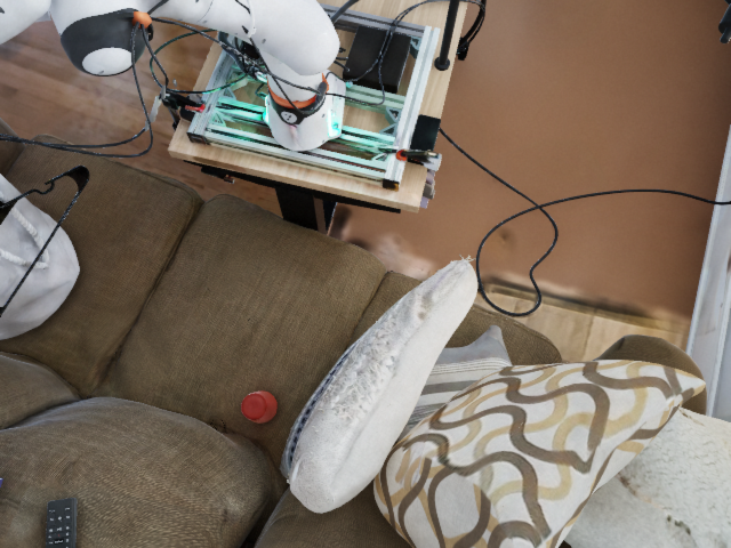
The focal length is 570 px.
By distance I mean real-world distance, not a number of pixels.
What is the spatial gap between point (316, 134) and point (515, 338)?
704 millimetres

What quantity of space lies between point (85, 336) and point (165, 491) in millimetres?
573

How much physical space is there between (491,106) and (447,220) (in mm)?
547

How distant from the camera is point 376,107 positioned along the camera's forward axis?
1.378 metres

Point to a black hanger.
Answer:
[83, 178]

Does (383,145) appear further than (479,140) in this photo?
No

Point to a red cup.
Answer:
[256, 412]

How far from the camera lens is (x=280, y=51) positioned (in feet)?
3.118

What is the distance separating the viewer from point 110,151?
2179 mm

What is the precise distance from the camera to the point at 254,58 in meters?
1.368

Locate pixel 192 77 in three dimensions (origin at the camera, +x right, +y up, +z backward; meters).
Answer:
(-0.702, 0.799, -2.307)

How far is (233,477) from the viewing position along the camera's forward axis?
115.8cm

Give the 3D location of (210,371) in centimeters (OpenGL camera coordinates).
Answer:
(-38.5, -24.3, -141.4)

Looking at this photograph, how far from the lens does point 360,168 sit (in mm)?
1288

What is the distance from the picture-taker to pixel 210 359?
142.4 cm

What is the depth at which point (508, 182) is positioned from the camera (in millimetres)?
2152

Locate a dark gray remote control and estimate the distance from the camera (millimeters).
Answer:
(55, 537), 922 millimeters

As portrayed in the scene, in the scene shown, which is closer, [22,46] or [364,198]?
[364,198]

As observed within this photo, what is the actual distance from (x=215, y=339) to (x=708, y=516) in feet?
3.649

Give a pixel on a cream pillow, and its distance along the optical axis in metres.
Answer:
[367, 428], 0.998 metres

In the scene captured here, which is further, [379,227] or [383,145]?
[379,227]
